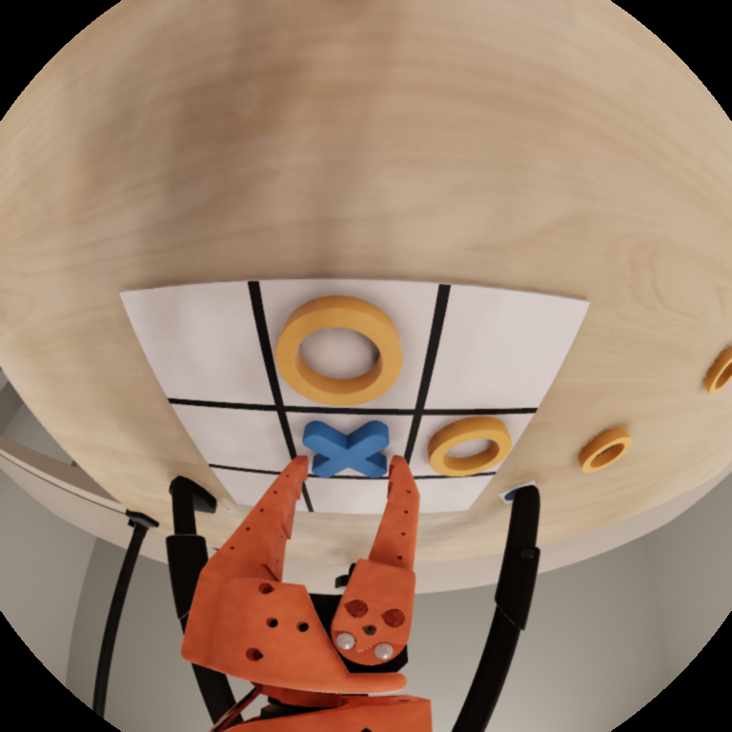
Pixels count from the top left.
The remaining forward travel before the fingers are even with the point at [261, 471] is 0.5 inches.
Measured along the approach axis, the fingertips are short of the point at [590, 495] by 1.1 inches.
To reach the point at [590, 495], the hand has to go right.
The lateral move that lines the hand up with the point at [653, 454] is 11.0 inches right.
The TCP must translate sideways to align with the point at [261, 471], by 2.0 inches left.
